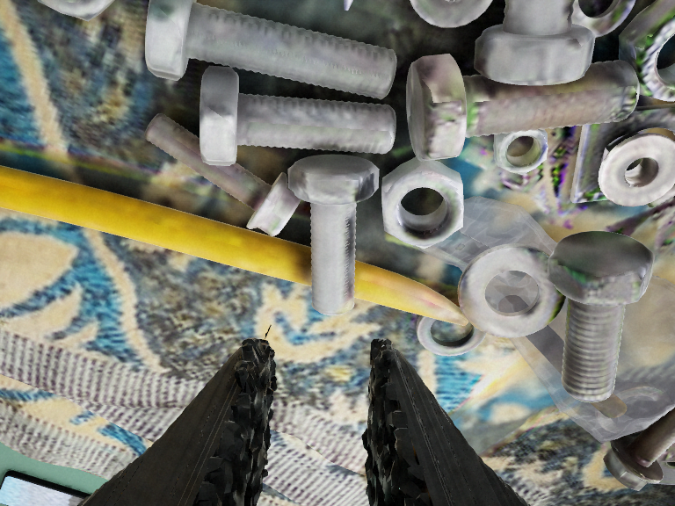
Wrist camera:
State the lateral offset of the large threaded hex bolt at (594, 300) with respect to the gripper tips. No need to be exact. Write numbers in words. Two inches to the right
What lateral offset do the fingertips have to make up to be aligned with the large flat washer at (547, 300)? No need to be exact. Write numbers in words. Two inches to the right
side-to-side offset of the long hex bolt at (164, 44) from fingertips
No need to be exact. Write numbers in words. One inch to the left
If the end effector travels 0.8 inches straight along where it's pointed, does it stop short of the yellow stick at (275, 251)? Yes
If we only count the gripper's forward direction, how far is the long hex bolt at (164, 44) from the fingertips? No need to be exact. Write numbers in words. One inch
For this frame, decide whether the end effector is aligned with the hex bolt at (353, 177) to within 2 inches. Yes
The gripper needs to line up with the spot at pixel (97, 445); what side-to-side move does that take? No need to be exact. Write numbers in words. Three inches to the left
Tell the distance of the fingers tips to the large hex bolt at (539, 29). No need to be exact. Write numbers in words. Three inches
